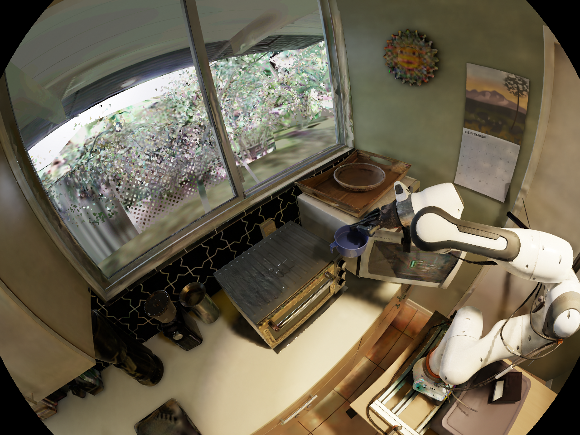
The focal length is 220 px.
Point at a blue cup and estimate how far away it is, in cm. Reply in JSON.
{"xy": [357, 242], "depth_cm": 67.4}
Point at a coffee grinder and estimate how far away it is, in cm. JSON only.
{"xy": [186, 328], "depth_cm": 73.0}
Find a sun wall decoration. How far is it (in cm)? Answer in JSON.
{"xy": [418, 55], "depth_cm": 70.1}
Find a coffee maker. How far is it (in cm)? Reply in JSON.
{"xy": [127, 350], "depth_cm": 58.1}
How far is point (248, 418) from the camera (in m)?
0.549
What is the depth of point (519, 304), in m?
0.799
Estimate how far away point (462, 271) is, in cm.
112.3
